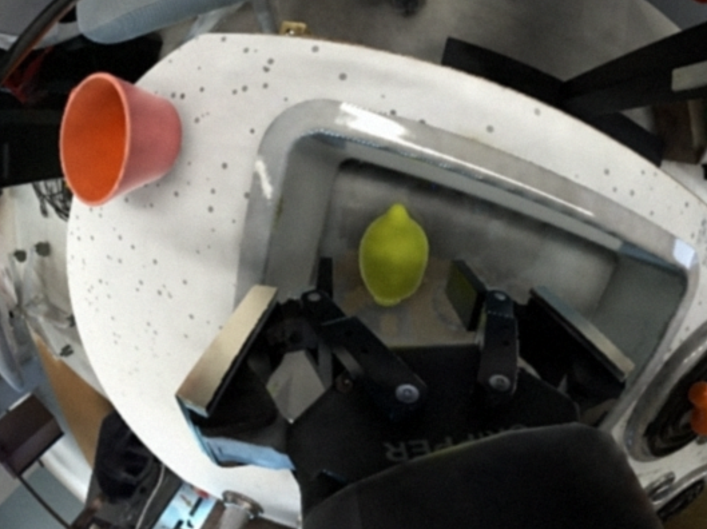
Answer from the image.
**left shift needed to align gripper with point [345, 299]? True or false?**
true

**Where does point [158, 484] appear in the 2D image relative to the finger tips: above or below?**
below

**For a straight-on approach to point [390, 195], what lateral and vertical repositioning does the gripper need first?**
right: 0.003 m, up: 0.031 m

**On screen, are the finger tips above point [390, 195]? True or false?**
false

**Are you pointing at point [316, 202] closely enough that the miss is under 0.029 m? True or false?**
false

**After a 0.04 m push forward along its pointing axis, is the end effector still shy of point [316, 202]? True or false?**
false

